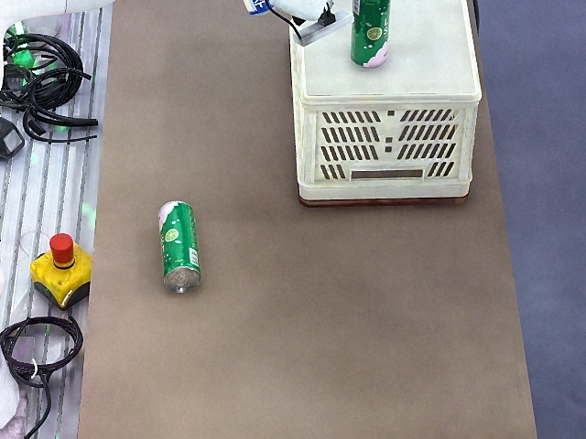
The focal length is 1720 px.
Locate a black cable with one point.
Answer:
[47, 113]

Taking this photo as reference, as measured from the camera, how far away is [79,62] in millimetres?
2859

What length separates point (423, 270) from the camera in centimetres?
243.1

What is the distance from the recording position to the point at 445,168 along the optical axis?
2.48 m

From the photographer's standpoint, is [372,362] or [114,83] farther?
[114,83]

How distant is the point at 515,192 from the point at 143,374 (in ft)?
5.44

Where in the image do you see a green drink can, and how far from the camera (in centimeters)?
(181, 252), 237.6 centimeters

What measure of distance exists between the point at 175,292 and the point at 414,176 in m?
0.42

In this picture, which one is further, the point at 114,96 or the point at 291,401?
the point at 114,96

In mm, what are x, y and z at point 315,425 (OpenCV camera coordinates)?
(29, 269, 2239)

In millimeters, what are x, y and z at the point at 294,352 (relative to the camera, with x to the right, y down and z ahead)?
(2, 180, 2324)

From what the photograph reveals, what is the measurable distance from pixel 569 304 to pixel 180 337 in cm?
141.6

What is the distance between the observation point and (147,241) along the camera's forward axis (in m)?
2.46

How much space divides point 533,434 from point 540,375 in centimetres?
120.5

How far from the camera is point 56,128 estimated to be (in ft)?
9.18

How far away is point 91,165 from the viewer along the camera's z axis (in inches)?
107.87

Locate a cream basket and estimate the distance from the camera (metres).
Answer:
[439, 43], 2.447 metres

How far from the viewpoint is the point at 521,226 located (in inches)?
145.99

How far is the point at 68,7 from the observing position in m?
1.88

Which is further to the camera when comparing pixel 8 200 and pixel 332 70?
pixel 8 200
